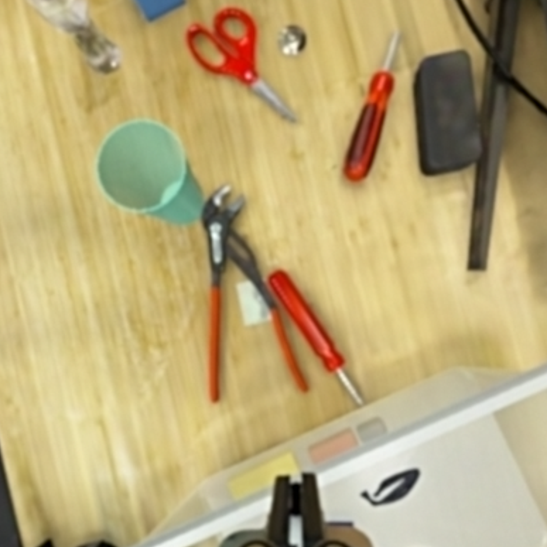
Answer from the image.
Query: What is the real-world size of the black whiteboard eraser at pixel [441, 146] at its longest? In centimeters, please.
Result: Somewhere around 11.9 cm.
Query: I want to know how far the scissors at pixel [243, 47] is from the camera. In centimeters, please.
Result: Approximately 30.6 cm.
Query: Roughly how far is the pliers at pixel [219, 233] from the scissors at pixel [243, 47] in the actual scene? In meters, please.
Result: I'd say 0.211 m.
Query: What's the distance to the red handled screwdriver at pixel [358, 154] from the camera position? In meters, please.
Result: Depth: 0.276 m.
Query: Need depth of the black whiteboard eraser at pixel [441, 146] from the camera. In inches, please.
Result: Close to 11.0 in.
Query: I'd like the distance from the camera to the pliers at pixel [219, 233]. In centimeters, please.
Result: Roughly 30.2 cm from the viewpoint.
